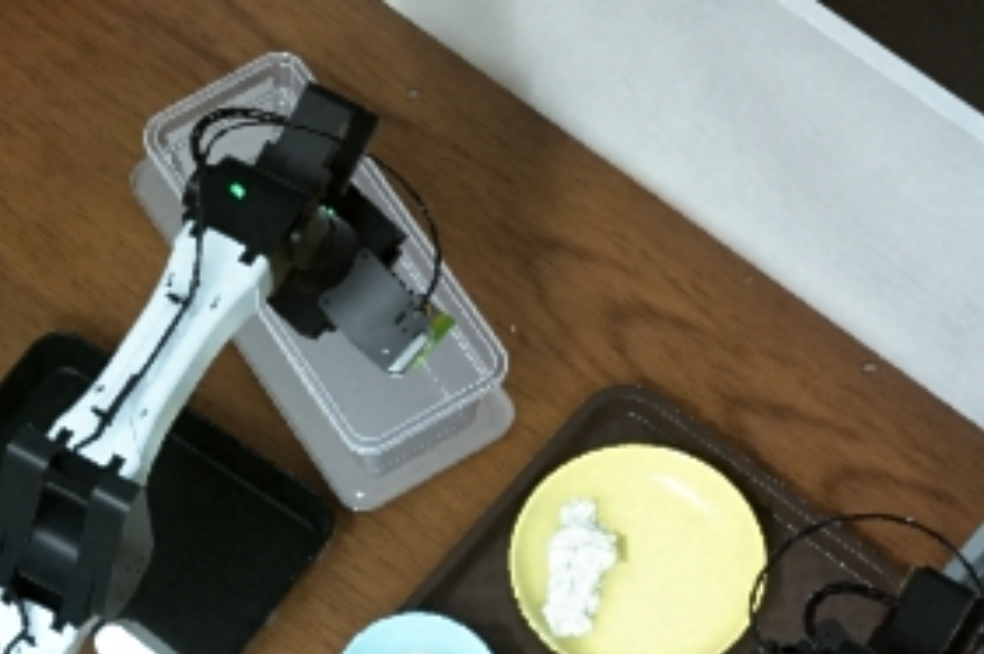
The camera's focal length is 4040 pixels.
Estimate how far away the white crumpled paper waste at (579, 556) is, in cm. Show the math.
Actual span ≈ 9.8 cm
Edges: (553, 630), (596, 511)
Span in pixels = sqrt((596 - 553)^2 + (630 - 511)^2) = 127 px
Depth = focal length * actual span / span in pixels = 4040 * 9.8 / 127 = 311.7 cm
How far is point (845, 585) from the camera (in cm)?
249.4
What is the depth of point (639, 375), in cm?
304.3
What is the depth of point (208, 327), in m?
2.613
